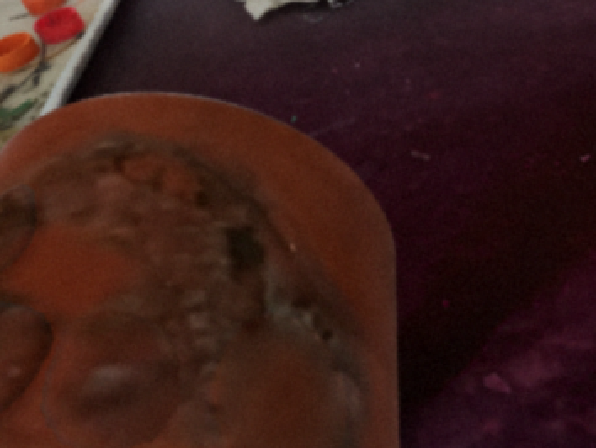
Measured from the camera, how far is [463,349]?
0.672 feet

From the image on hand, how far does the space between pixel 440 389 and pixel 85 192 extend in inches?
5.04

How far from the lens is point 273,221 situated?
0.127 meters

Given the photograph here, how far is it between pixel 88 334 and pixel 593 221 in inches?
7.42

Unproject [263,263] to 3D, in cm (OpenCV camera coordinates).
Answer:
(-0.6, 0.7, 11.9)

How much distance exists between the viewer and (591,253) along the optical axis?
0.701ft

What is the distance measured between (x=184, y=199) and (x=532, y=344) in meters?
0.131

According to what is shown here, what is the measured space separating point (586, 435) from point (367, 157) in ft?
0.509

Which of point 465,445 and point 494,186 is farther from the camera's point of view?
point 494,186

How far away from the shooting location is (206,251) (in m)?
0.116

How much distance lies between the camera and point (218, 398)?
0.324 feet

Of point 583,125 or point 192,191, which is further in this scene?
point 583,125

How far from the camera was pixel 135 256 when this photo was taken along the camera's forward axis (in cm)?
11.2

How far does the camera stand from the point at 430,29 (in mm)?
348

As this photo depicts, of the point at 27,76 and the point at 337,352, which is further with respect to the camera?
the point at 27,76

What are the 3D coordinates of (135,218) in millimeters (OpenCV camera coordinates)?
(-29, -1, 118)

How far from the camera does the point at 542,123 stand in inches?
10.52

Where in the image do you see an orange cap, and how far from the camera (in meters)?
(0, 51), 0.473 meters
